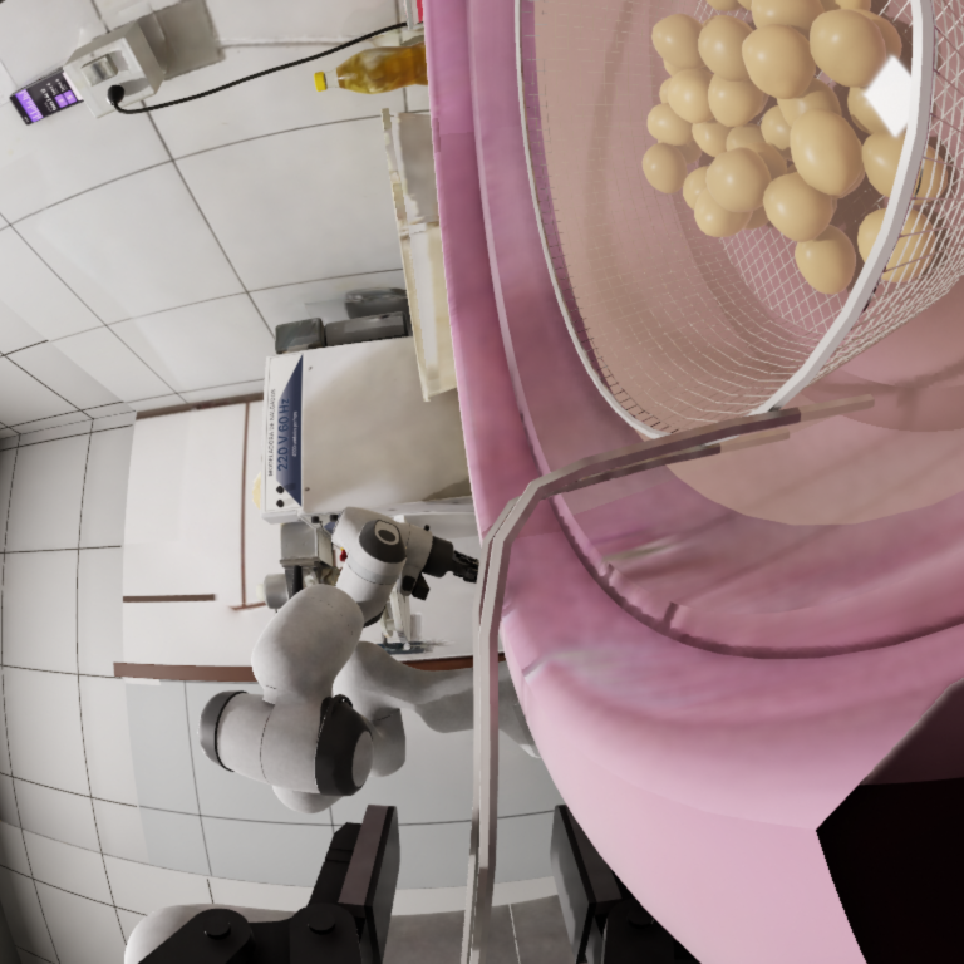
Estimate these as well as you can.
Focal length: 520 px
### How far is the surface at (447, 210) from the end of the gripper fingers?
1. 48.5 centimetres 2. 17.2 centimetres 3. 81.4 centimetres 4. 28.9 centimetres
4. 28.9 centimetres

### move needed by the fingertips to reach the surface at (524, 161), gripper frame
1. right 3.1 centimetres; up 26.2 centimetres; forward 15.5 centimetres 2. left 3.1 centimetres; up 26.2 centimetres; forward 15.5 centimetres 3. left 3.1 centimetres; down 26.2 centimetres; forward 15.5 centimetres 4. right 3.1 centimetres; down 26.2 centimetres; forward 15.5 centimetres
1. right 3.1 centimetres; up 26.2 centimetres; forward 15.5 centimetres

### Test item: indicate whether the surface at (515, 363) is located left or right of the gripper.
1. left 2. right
2. right

